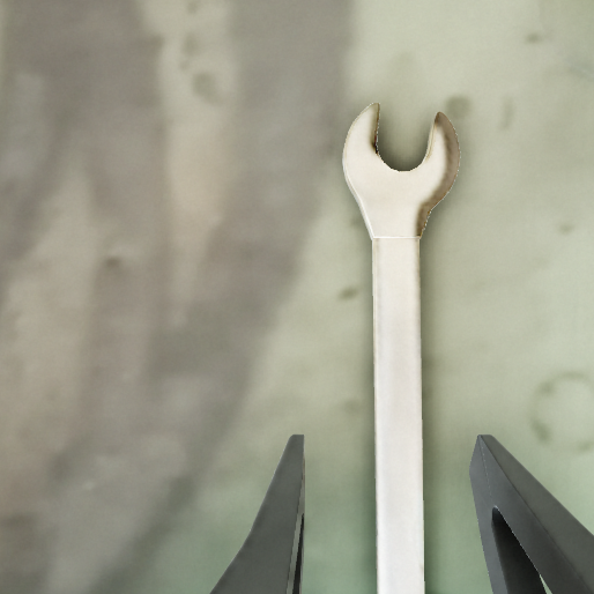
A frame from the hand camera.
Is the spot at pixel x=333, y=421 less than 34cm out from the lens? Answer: yep
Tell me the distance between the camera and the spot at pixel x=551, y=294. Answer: around 13.6cm
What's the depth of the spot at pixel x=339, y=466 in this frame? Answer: around 14.0cm
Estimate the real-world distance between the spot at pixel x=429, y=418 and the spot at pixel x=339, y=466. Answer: around 2.9cm
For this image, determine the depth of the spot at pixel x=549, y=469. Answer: around 13.7cm
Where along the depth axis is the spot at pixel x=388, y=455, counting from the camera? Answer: around 13.4cm
